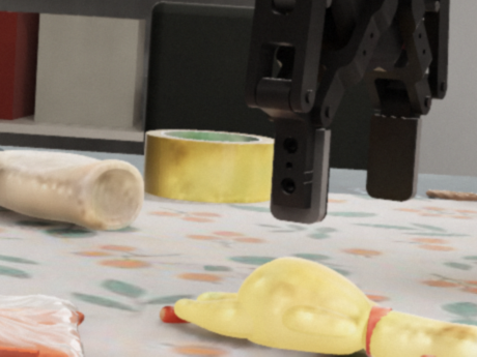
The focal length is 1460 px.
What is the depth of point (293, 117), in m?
0.558
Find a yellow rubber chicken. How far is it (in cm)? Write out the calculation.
Pixel: (344, 324)
Endpoints: (325, 353), (335, 271)
Span in pixels = sqrt((335 - 325)^2 + (353 - 271)^2) = 83 px
True span ≈ 3.5 cm
Depth = focal length * true span / span in pixels = 1460 * 3.5 / 83 = 61.6 cm
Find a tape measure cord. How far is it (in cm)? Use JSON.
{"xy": [449, 196], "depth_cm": 117.7}
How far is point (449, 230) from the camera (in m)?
1.003
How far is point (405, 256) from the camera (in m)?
0.879
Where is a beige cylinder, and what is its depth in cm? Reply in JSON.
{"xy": [67, 195], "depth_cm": 88.7}
